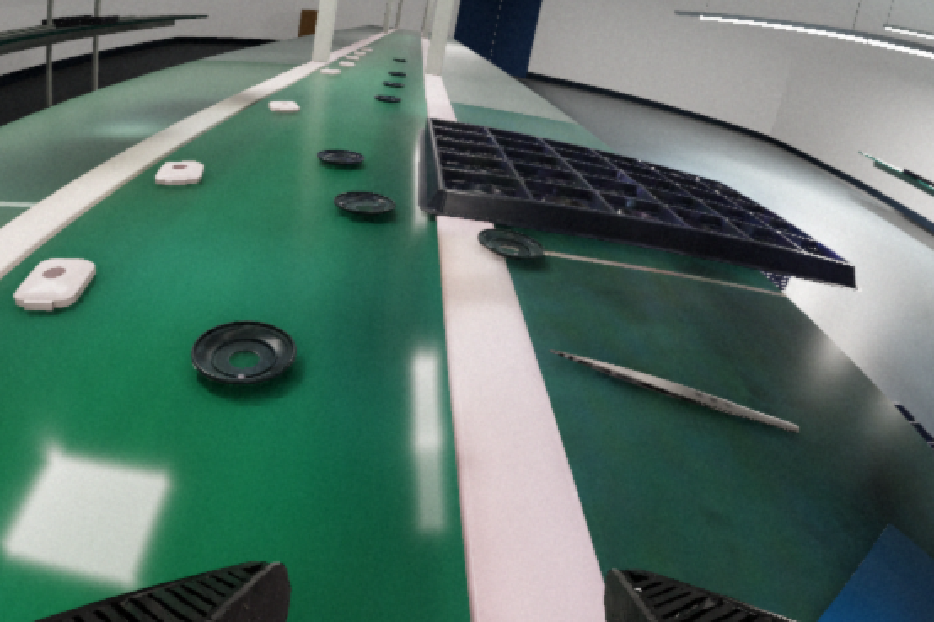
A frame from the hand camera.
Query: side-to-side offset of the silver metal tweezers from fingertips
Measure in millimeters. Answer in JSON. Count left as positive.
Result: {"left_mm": -104}
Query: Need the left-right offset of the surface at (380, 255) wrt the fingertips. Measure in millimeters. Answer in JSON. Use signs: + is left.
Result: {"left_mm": 56}
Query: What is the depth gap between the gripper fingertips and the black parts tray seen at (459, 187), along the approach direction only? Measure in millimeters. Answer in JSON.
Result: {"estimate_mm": 374}
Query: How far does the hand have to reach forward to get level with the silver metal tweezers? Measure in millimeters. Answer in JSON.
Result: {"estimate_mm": 153}
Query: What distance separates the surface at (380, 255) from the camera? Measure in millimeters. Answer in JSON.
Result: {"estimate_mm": 337}
